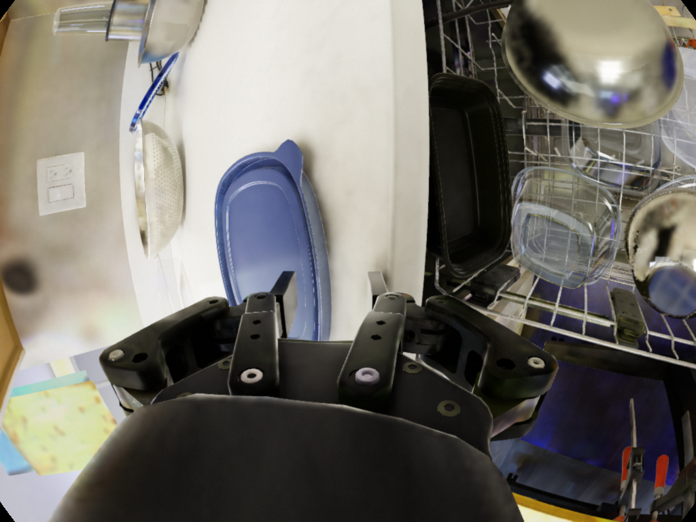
- How far away from the viewer does the clear container at (x=557, y=242) sit?
- approx. 30.7 cm
- Depth of the steel bowl at (x=160, y=31) from the viewer?
- approx. 26.7 cm
- In this picture, how far from the camera is the metal colander at (x=152, y=195)?
- approx. 35.4 cm
- How far from the camera would you say the blue lid at (x=164, y=69) is?
- approx. 35.4 cm
